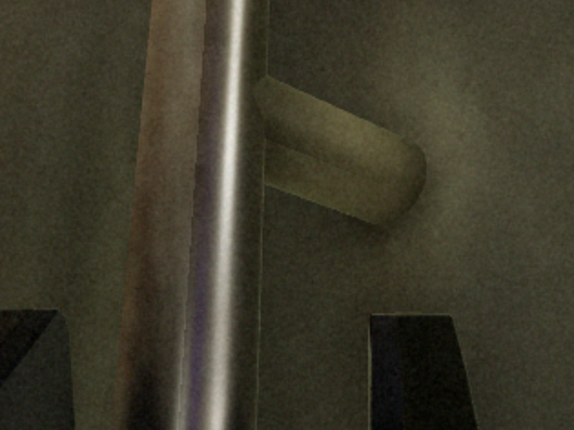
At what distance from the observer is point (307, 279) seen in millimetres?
110

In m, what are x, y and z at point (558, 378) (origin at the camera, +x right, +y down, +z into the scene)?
(0.024, 0.014, 0.079)

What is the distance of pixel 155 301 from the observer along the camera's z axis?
0.077 metres

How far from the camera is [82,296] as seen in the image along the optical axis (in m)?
0.156

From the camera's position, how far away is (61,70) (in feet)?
0.631

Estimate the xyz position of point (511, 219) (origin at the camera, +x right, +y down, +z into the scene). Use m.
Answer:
(0.022, 0.000, 0.088)

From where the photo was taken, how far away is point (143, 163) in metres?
0.084

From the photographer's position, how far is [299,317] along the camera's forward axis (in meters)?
0.109

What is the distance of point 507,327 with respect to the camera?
0.085 meters

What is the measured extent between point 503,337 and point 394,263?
18 mm

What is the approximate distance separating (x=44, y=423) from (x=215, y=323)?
15mm

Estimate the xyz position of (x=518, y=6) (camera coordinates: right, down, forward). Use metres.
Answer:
(0.024, -0.022, 0.094)

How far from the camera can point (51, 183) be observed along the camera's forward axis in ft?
0.589

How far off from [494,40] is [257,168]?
31 mm

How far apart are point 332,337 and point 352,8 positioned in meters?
0.043

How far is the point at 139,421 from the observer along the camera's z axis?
73 millimetres
